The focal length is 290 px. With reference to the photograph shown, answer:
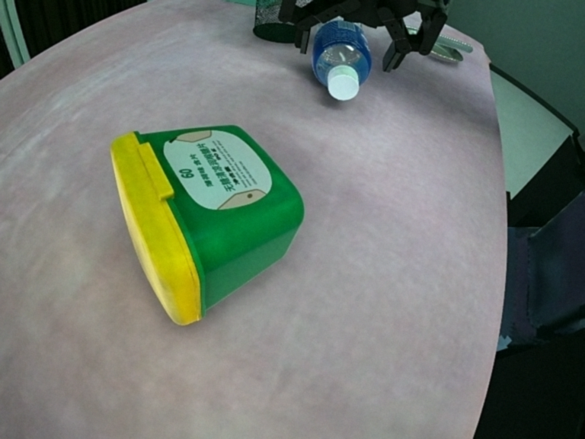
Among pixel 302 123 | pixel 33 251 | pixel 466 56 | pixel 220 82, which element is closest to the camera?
pixel 33 251

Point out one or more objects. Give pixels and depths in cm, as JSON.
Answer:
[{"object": "green box", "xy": [232, 247], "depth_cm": 10.9}, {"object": "black pen holder", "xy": [274, 37], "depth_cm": 35.2}]

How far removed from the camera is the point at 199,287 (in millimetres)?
104

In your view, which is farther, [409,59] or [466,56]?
[466,56]

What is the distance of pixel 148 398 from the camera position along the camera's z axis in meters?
0.12

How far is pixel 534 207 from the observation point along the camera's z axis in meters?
0.48

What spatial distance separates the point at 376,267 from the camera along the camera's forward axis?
18.0 centimetres

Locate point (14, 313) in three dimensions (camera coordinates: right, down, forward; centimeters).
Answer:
(-18.1, 6.1, 12.1)

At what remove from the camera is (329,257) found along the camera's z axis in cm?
17.9

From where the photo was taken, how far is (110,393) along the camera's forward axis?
0.374 feet

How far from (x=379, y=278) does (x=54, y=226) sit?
228mm

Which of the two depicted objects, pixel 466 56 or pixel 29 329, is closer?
pixel 29 329

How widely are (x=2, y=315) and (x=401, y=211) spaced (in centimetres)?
29.8

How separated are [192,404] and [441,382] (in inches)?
5.59

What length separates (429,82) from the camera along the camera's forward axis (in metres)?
0.35

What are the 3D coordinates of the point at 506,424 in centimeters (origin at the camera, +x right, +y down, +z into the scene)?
(23.8, 22.9, 20.5)

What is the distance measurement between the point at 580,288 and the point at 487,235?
0.706ft

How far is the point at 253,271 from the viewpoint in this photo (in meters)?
0.14
